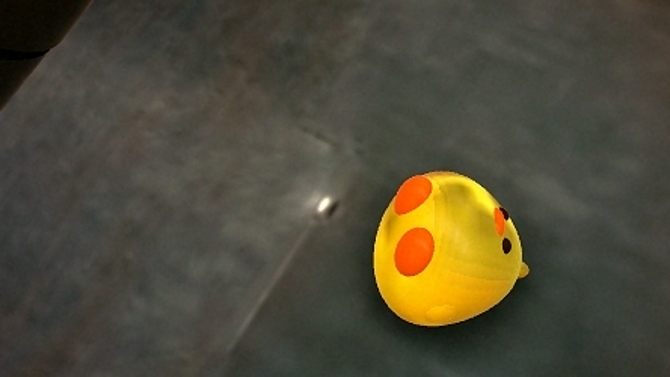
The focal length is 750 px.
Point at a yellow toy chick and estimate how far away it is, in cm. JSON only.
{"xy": [456, 273], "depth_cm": 15.7}
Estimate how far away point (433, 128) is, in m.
0.205
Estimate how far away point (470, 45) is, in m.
0.213
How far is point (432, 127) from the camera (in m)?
0.205
